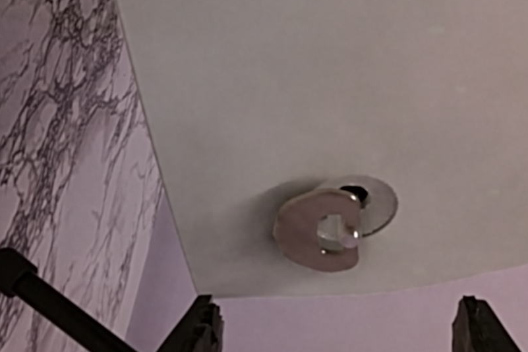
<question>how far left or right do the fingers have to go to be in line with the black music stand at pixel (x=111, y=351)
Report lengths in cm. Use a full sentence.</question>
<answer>I need to move sideways to line up with the black music stand at pixel (x=111, y=351), and the move is 9.5 cm left.</answer>
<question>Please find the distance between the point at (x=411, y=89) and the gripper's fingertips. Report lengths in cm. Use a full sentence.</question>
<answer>The Euclidean distance from the gripper fingertips to the point at (x=411, y=89) is 4.4 cm.</answer>
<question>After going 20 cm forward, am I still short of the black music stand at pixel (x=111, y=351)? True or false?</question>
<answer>false</answer>
